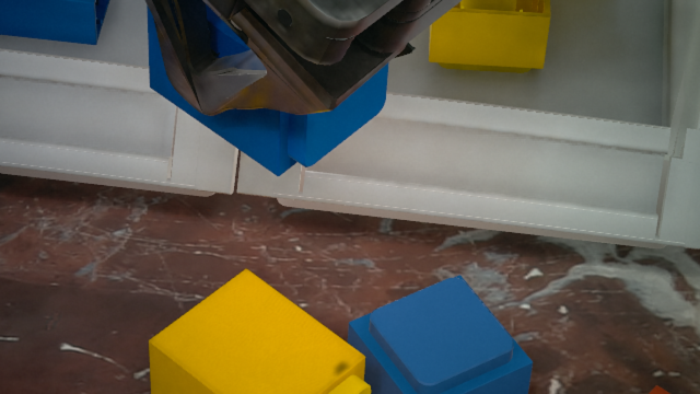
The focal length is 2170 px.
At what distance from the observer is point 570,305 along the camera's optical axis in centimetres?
55.2

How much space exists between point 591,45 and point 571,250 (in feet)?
0.252

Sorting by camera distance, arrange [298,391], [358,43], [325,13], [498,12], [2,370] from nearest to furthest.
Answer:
1. [325,13]
2. [358,43]
3. [298,391]
4. [2,370]
5. [498,12]

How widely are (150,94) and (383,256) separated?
7.5 cm

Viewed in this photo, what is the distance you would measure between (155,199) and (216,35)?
135 millimetres

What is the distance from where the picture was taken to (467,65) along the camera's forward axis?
605 mm

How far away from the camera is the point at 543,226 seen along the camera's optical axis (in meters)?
0.530

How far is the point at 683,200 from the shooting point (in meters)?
0.527

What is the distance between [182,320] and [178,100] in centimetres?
5.9

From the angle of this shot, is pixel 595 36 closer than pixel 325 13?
No

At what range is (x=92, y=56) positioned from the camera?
1.983 ft

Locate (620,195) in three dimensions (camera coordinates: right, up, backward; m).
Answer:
(0.066, 0.000, -0.532)

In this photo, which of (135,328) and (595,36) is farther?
(595,36)

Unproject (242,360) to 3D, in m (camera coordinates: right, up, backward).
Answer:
(-0.024, -0.037, -0.493)

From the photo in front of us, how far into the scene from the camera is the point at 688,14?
0.577 metres

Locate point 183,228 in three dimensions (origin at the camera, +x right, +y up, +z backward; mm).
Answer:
(-43, -8, -566)

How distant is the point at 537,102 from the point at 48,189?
0.136 metres

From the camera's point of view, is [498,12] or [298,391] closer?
[298,391]

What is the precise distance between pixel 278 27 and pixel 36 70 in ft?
0.613

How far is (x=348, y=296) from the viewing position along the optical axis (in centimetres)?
55.1

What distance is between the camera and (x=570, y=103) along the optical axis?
59.9cm

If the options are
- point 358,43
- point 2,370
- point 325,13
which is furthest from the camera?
point 2,370

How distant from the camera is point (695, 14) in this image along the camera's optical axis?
1.841 ft
